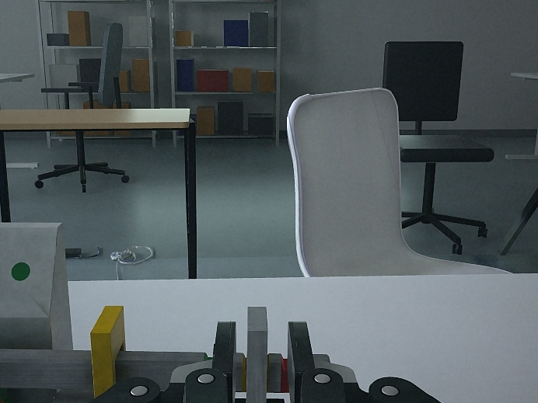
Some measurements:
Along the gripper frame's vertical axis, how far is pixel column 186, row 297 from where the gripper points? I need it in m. 0.131 m down
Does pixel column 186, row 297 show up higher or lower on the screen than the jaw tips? Higher
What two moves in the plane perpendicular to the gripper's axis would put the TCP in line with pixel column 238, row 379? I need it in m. 0.009 m left; 0.026 m down
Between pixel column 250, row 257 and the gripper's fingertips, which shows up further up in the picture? Pixel column 250, row 257
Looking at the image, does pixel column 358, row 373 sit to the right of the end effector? Yep
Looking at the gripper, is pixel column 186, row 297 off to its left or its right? Left
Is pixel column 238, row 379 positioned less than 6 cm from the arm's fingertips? Yep
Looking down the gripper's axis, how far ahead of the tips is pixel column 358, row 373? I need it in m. Approximately 0.197 m
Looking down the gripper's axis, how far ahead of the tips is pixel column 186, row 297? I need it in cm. Approximately 33.3 cm
